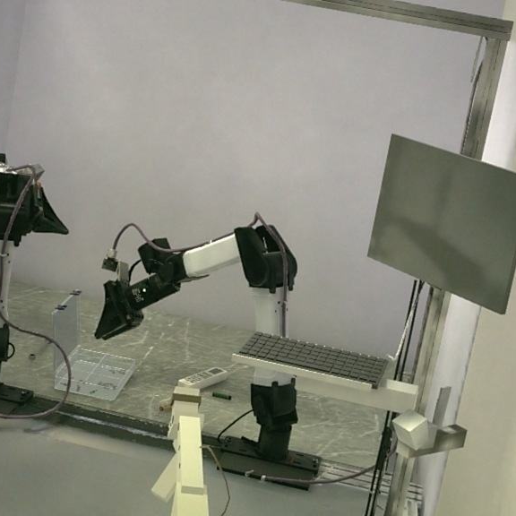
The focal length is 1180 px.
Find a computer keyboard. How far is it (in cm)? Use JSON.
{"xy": [304, 355], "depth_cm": 193.4}
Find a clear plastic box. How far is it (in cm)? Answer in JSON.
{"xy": [95, 371], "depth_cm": 257.9}
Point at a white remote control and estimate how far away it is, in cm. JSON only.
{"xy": [214, 375], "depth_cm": 268.5}
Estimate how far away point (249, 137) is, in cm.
299.6
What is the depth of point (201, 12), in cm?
294.5
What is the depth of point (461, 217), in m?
1.786
